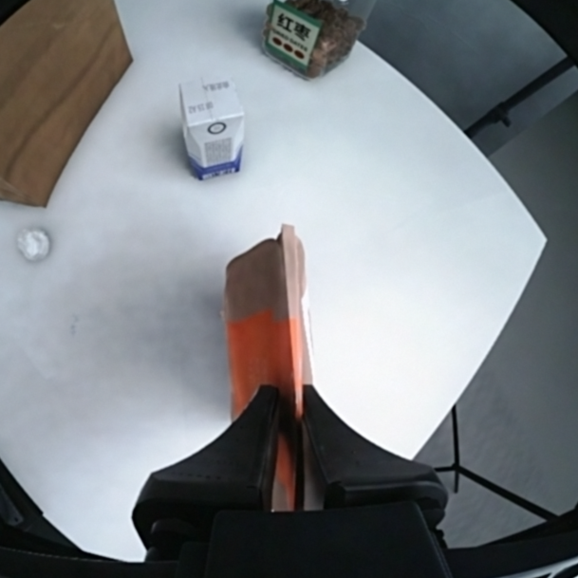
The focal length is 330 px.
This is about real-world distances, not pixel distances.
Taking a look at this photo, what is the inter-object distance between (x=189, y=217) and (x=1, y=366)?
257 millimetres

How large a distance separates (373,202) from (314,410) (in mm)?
290

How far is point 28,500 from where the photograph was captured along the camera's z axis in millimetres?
225

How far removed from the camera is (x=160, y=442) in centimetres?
27.1

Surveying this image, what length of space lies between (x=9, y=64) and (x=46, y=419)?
0.320 m

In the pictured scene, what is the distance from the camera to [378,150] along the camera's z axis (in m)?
0.351

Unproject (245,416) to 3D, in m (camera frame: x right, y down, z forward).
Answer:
(-0.013, 0.036, 0.089)

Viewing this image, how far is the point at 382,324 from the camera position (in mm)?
324

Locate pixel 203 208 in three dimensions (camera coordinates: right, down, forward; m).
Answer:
(-0.082, -0.079, 0.308)

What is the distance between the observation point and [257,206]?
0.317m

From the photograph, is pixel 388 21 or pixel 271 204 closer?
pixel 271 204

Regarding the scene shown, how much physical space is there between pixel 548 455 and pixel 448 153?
5.748 ft

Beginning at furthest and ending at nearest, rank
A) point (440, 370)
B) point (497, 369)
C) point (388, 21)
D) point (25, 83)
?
1. point (497, 369)
2. point (388, 21)
3. point (440, 370)
4. point (25, 83)

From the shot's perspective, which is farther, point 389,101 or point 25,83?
point 389,101

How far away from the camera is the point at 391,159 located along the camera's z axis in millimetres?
352

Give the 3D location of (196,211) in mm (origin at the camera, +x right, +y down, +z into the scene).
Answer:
(-88, -76, 307)

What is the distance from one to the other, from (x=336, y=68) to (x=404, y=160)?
151mm

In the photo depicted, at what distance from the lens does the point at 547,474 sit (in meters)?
1.195

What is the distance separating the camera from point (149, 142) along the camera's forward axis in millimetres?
307

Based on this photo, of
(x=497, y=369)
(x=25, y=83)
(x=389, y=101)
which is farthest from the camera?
(x=497, y=369)

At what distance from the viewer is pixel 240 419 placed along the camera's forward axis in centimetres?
8.8

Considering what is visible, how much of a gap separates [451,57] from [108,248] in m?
0.708

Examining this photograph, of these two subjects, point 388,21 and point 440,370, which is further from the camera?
point 388,21
